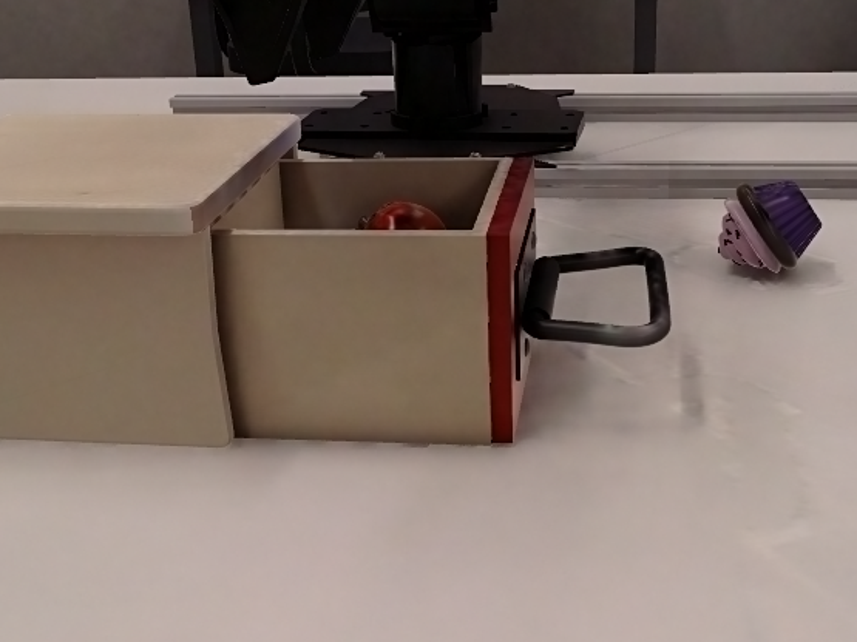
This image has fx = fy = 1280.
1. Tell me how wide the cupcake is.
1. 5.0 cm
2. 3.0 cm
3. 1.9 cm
1.
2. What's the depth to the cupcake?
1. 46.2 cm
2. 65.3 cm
2.
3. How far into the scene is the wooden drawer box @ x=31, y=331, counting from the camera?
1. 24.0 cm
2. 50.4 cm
2.
